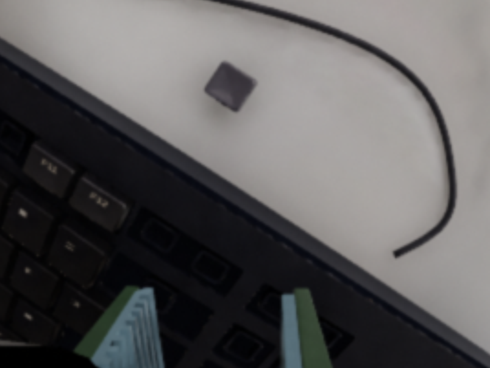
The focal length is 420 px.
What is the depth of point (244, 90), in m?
0.12
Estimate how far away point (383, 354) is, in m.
0.13
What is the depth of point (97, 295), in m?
0.13
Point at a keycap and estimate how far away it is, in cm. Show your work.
Position in the image: (223, 81)
Endpoints: (220, 102), (241, 70)
Size in the image = sqrt((241 - 220)**2 + (102 - 70)**2) = 38 px
Real size ~ 1.1 cm
Distance = focal length * real size / size in the image = 420 * 1.1 / 38 = 12.2 cm
